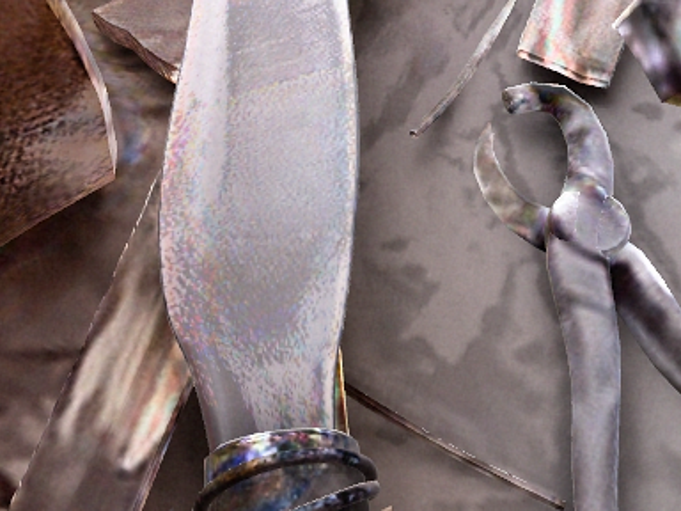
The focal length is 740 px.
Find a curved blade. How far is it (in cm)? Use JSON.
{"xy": [249, 128], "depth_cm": 19.3}
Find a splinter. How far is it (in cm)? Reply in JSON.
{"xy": [504, 15], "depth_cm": 24.3}
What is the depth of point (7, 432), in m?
0.185
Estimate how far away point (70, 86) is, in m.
0.150
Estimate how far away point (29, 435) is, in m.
0.185
